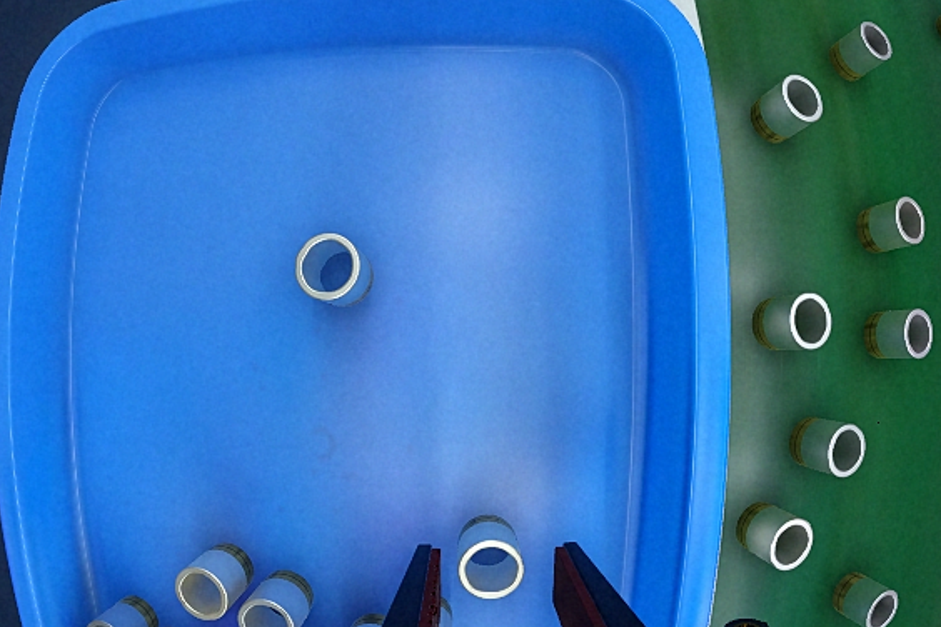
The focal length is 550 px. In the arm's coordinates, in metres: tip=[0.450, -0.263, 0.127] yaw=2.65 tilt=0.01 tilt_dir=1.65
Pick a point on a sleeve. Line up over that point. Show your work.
Sleeve: at (469, 541)
Spot straight below the gripper: (491, 539)
Error right in the picture ≈ -0.009 m
Error up in the picture ≈ 0.008 m
Picture right, in the arm's axes = (cos(yaw), sin(yaw)) = (cos(2.65), sin(2.65)) = (-0.882, 0.472)
Picture up, in the arm's axes = (-sin(yaw), cos(yaw)) = (-0.472, -0.882)
Move = error right × picture right + error up × picture up = -0.009 × (-0.882, 0.472) + 0.008 × (-0.472, -0.882) = (0.004, -0.011) m
New position = tip + move = (0.450, -0.263) + (0.004, -0.011) = (0.454, -0.274) m
Distance to move = √(0.004² + (-0.011)²) = 0.012 m
Lined up before moving (within 0.02 m)? 0.012 < 0.02, so yes
